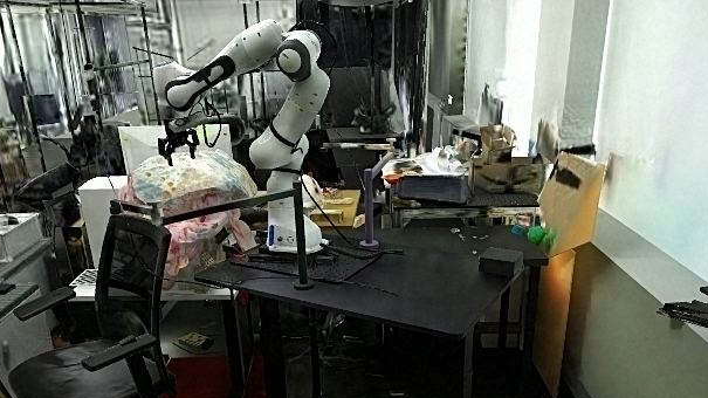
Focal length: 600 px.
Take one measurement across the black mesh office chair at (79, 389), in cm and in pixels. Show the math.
Actual size ≈ 54.3 cm
Edge pixels: (15, 395), (176, 381)
Apparent size = √((176 − 15)² + (395 − 381)²) = 162 px
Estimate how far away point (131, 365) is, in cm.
192.1
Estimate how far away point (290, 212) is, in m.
2.049
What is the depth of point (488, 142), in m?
3.190
